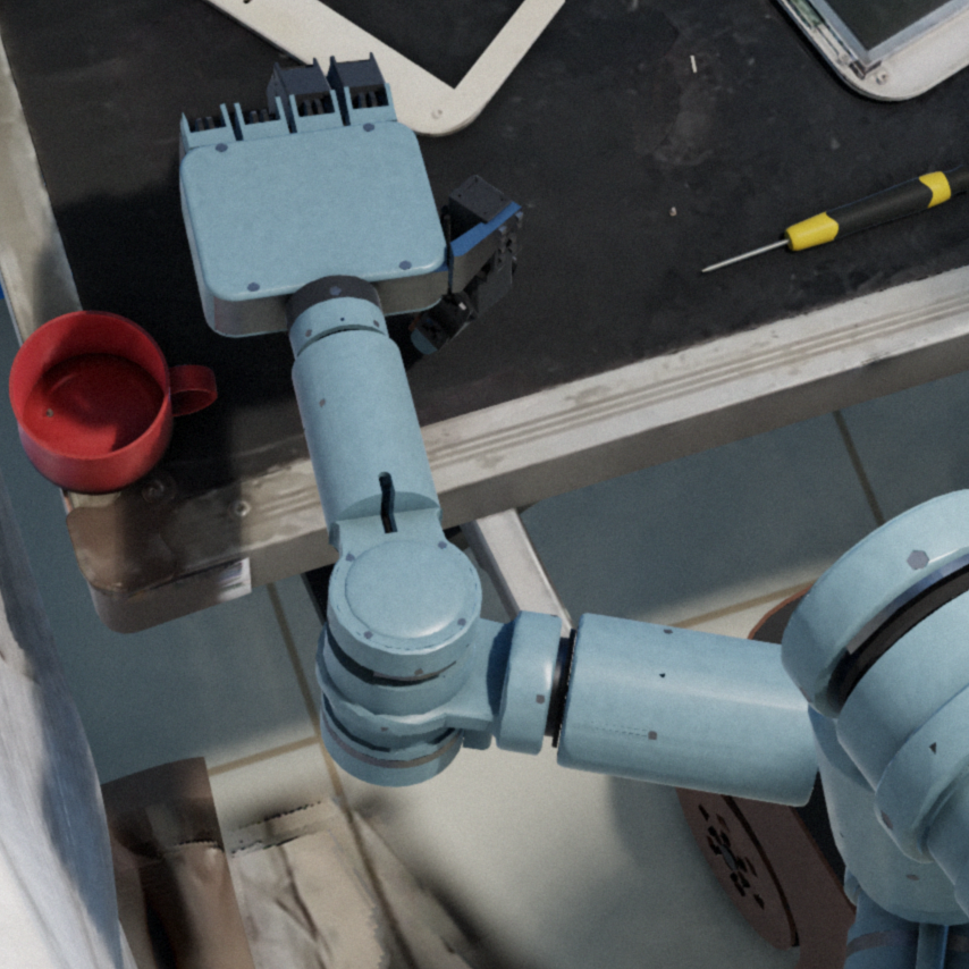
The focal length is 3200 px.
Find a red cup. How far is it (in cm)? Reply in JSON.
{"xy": [108, 390], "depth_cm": 153.7}
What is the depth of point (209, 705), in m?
2.237
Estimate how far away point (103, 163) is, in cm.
158.1
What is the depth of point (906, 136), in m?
1.596
